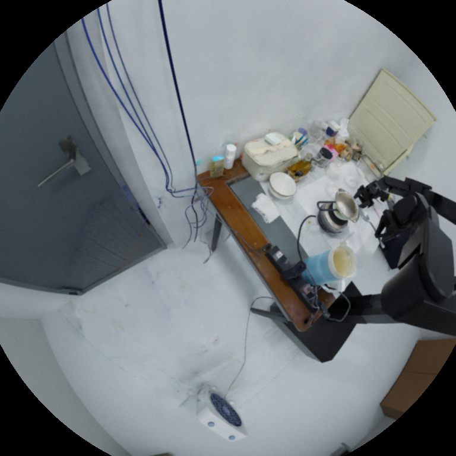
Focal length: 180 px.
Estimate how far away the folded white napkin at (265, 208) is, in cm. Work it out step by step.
Real size ≈ 11.0 cm
Edge pixels: (255, 197), (275, 218)
Apparent size = √((275 - 255)² + (218 - 197)²) = 29 px
Distance from the camera = focal length · real size / apparent size = 180 · 11.0 / 29 = 68.3 cm
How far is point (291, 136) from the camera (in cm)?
68.5
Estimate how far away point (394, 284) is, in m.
0.17
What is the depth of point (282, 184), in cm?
67.4
